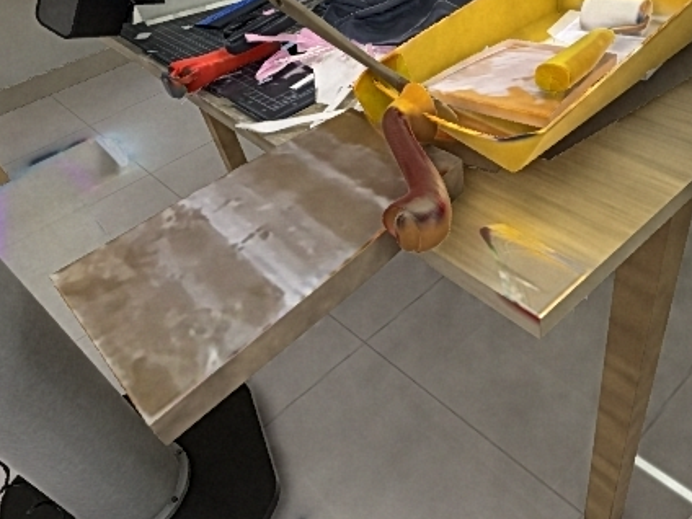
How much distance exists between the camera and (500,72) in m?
0.428

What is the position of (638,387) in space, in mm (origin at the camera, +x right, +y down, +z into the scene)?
(339, 148, 619)

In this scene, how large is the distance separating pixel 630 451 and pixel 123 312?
68.7 cm

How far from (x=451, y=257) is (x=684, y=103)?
236 mm

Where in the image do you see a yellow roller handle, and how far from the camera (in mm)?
(572, 62), 376 mm

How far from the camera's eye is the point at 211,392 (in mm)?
305

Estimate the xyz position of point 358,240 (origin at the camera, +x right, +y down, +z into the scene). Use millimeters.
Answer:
(9, -11, 339)

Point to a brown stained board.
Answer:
(304, 257)

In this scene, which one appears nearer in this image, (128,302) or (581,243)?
(581,243)

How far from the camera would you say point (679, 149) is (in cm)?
36.8

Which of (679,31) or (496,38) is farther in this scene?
(496,38)

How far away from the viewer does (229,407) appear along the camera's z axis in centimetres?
128.1

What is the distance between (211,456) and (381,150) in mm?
975

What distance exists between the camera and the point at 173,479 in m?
1.155

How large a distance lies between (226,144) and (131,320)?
116.4cm

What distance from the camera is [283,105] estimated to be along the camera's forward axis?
53.4cm

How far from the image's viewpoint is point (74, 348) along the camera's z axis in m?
0.949

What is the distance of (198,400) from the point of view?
301 millimetres
